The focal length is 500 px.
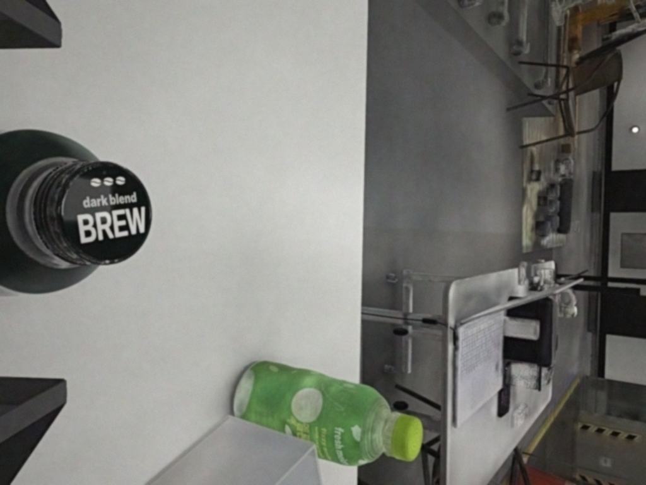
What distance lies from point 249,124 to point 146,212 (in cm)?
25.3

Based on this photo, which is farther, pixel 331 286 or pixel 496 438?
pixel 496 438

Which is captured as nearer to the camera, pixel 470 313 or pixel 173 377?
pixel 173 377

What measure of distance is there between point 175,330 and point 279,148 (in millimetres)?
190

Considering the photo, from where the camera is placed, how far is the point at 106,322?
12.64 inches

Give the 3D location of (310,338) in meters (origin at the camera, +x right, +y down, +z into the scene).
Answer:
(-0.013, 0.098, 0.509)

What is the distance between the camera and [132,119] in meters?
0.33

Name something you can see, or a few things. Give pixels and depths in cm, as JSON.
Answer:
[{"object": "phone", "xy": [501, 407], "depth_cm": 145.3}, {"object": "laptop", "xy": [481, 372], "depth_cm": 128.8}, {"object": "green bottle", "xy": [318, 405], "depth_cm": 37.1}]

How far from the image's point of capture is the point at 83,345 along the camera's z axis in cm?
30.9

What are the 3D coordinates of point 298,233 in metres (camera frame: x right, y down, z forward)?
(-0.024, -0.008, 0.488)

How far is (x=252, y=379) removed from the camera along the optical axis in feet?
1.35

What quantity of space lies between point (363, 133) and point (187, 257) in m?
0.29

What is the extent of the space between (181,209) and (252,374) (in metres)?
0.15

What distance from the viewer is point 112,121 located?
0.32 meters

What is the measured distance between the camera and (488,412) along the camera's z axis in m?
1.40

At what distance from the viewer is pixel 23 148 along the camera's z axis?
0.19 metres

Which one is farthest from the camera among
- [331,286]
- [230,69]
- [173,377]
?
[331,286]

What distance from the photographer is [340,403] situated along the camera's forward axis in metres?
0.36
